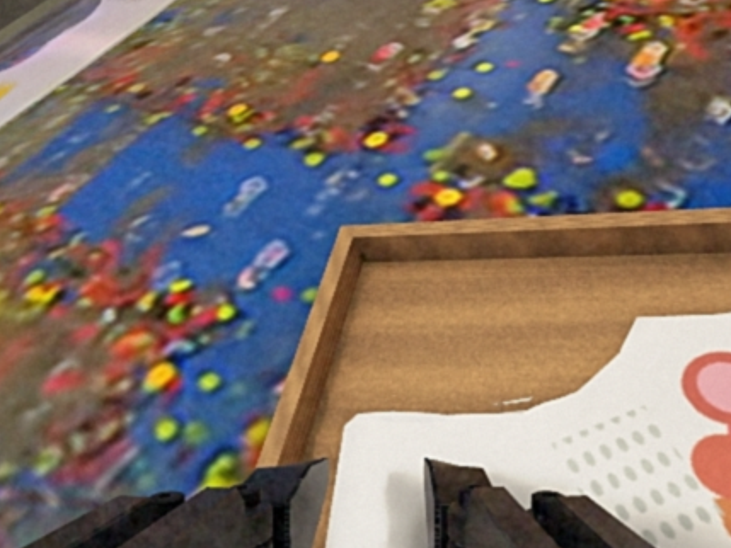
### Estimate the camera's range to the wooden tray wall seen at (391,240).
Its depth is about 26.8cm.

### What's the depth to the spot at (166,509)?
Somewhere near 9.8cm.

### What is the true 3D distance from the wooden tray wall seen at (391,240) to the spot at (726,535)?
17.2cm

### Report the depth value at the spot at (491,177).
About 31.2cm from the camera.

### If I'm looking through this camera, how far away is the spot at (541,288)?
Around 24.2cm.

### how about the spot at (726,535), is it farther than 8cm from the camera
Yes.

